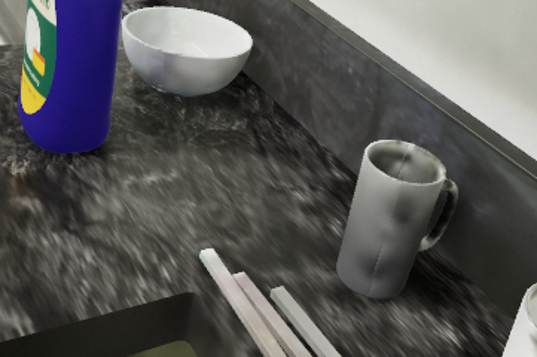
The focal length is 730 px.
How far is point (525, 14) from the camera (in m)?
0.499
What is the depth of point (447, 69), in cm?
56.0
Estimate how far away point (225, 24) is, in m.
0.730
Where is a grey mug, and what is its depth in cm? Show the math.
Pixel: (403, 200)
Edge pixels: (380, 298), (418, 146)
Span in pixels = sqrt((418 - 380)**2 + (298 - 146)**2) = 157 px
Real span ~ 10.4 cm
Depth = focal length * real span / span in pixels = 730 * 10.4 / 157 = 48.4 cm
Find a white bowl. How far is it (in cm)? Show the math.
Pixel: (164, 61)
Edge pixels: (125, 52), (249, 52)
Span in pixels = 249 - 125 = 124 px
Real span ~ 11.0 cm
Depth = focal length * real span / span in pixels = 730 * 11.0 / 124 = 64.8 cm
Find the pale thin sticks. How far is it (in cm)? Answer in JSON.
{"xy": [267, 329], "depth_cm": 43.0}
